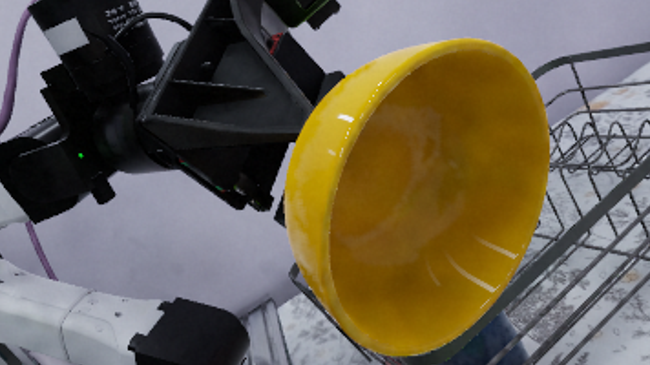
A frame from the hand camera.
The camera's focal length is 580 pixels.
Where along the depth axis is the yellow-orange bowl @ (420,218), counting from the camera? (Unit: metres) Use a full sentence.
The yellow-orange bowl @ (420,218) appears at a camera distance of 0.251 m.
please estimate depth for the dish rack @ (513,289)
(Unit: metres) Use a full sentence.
From where the picture was taken, the dish rack @ (513,289) is about 0.348 m away.
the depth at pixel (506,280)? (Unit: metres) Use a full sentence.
The picture puts pixel (506,280) at a depth of 0.228 m.
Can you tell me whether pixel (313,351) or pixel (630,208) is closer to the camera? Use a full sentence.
Comparing pixel (313,351) with pixel (630,208), the nearer to the camera is pixel (630,208).
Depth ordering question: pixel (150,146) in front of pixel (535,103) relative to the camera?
No.
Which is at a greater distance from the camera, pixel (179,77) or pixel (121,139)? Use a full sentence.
Between pixel (179,77) and pixel (121,139), the object deeper in the scene is pixel (121,139).
